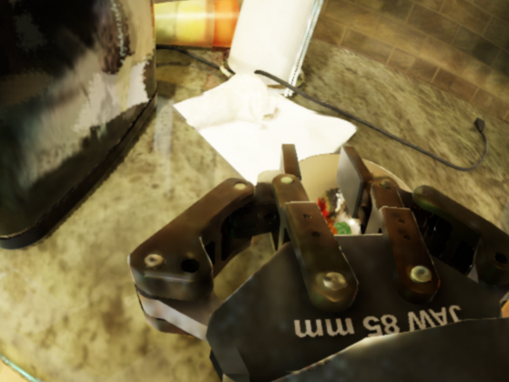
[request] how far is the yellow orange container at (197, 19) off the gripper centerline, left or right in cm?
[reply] 12.0cm to the left.
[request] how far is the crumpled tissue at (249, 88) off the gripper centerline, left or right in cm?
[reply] 4.4cm to the left.
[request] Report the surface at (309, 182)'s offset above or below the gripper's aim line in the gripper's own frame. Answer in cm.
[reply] 5.6cm down.
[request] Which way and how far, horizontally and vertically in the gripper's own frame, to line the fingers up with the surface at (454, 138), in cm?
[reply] 27.0cm to the right and 9.3cm down.
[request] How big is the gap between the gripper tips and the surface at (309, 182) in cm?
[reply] 9.2cm.
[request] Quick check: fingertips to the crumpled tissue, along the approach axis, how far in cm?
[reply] 19.0cm.
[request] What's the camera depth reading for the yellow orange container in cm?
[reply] 39.5cm.
